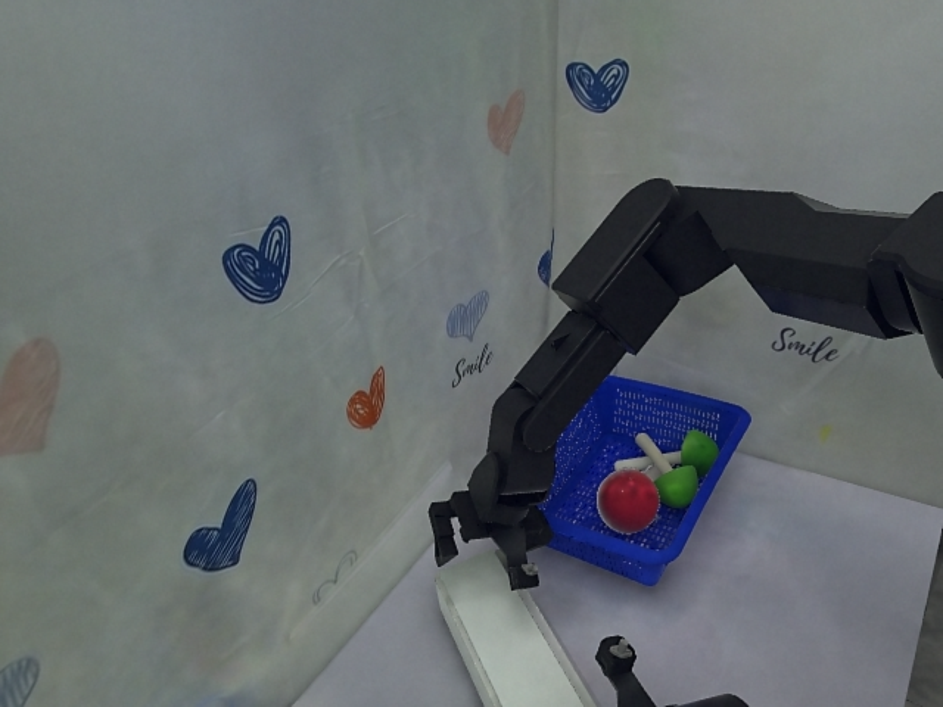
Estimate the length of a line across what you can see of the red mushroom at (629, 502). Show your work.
Real span ~ 9.1 cm
Endpoints: (629, 467), (629, 532)
Span in pixels = 532 - 467 = 65 px
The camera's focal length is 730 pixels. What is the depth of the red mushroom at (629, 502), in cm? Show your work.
Distance = focal length * real span / span in pixels = 730 * 9.1 / 65 = 102.2 cm
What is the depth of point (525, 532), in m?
0.87
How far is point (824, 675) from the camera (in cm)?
84.0
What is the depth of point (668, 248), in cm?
77.2
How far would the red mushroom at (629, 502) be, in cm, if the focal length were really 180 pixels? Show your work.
Distance = focal length * real span / span in pixels = 180 * 9.1 / 65 = 25.2 cm
